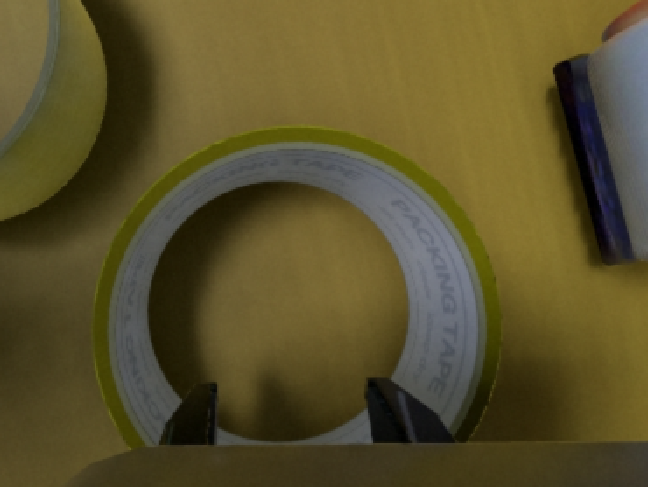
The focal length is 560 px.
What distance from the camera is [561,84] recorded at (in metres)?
0.158

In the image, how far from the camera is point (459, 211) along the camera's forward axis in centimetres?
12.3

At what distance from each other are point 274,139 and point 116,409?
65 millimetres

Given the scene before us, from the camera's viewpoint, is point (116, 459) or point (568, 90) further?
point (568, 90)

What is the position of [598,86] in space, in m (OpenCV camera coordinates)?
(0.062, -0.036, 0.146)

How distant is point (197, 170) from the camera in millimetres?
114

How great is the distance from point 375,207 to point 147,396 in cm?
7.6

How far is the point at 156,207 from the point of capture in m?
0.113

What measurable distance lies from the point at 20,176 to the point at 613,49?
13.4 cm

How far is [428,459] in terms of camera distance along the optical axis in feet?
0.066

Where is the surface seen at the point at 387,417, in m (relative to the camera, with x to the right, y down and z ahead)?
(0.011, 0.032, 0.106)

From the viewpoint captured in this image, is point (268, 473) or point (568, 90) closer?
point (268, 473)

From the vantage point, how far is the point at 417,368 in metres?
0.153

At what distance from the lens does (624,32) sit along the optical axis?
0.131 metres

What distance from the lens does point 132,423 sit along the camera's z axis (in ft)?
0.362
